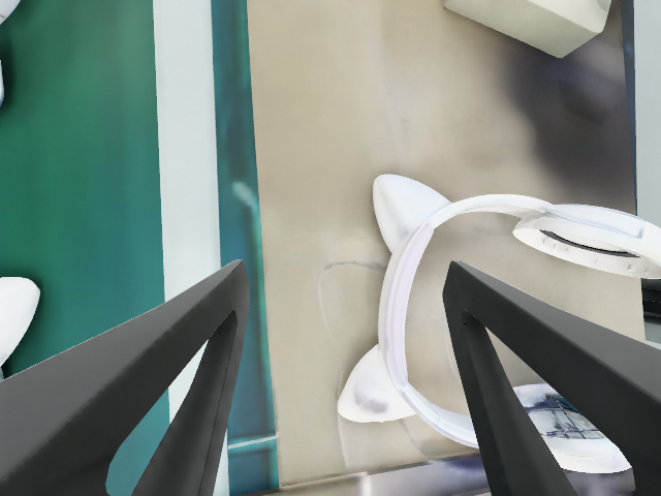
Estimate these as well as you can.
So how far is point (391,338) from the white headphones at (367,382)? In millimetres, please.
36 mm
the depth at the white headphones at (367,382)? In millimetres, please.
216 mm
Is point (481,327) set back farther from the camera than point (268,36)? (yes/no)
No
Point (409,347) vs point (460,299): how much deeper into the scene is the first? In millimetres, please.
159 mm
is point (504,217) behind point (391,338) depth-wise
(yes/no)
Yes
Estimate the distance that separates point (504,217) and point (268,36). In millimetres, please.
222 mm
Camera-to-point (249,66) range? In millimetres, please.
228 mm
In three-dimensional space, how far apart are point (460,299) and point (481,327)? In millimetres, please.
9 mm
